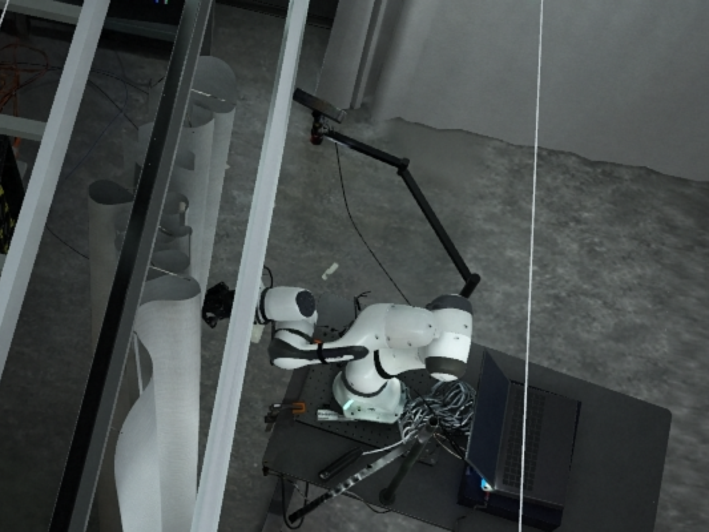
Query: Kindly provide the distance between the black cylinder at column 331, row 467 and the point at column 342, row 16. Answer in m. Format: JSON
Result: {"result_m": 2.06}
Query: Kindly provide the distance between the point at column 608, row 410 and the point at column 506, row 476. Answer in m. Format: JSON
Result: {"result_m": 0.50}
Query: Kindly provide the distance between the point at column 515, row 365 and the point at column 236, row 476. Answer in m. Format: JSON
Result: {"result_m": 1.28}
Query: Kindly provide the distance between the point at column 567, row 434 and the point at column 640, row 403. Answer in m. Format: JSON
Result: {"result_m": 0.37}
Query: How much distance separates the camera from the black cylinder at column 331, row 467 in m? Format: JSON
Result: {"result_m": 3.09}
Query: How far away does the point at column 236, row 476 sit from the point where this was shot in m? Format: JSON
Result: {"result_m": 4.04}
